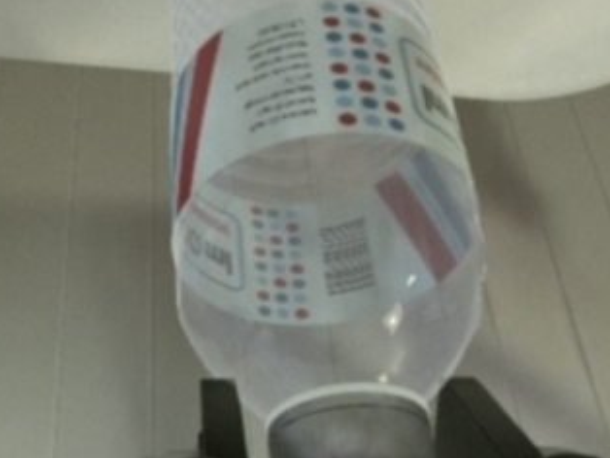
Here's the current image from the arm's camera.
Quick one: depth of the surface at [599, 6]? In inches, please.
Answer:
Approximately 12.6 inches.
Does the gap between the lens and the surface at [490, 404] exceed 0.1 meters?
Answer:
Yep.
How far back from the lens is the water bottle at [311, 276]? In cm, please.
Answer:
Approximately 14.6 centimeters.
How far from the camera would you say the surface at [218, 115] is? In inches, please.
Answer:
Approximately 6.7 inches.
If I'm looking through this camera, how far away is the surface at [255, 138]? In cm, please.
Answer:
Approximately 16.0 centimeters.
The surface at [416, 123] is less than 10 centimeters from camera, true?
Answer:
Nope.
